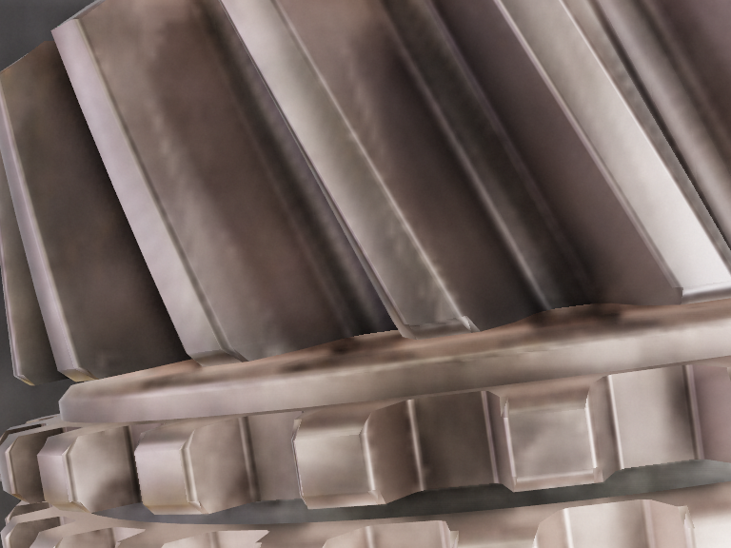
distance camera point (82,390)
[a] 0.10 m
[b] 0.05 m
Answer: [b] 0.05 m
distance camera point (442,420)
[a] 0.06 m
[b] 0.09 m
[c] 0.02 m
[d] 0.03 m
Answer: [d] 0.03 m
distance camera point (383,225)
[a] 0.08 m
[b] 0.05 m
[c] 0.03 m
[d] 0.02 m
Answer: [c] 0.03 m
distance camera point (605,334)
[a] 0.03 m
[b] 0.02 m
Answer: [a] 0.03 m
